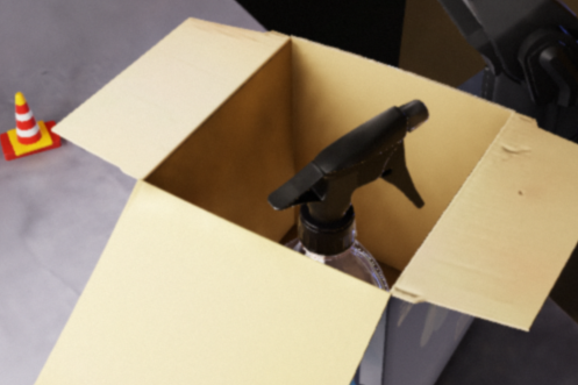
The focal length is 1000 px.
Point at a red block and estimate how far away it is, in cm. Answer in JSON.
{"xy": [4, 140], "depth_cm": 75.7}
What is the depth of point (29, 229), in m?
0.695
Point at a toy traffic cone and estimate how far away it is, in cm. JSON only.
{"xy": [37, 133], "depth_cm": 74.9}
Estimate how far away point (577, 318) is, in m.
0.826
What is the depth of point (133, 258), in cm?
48.5
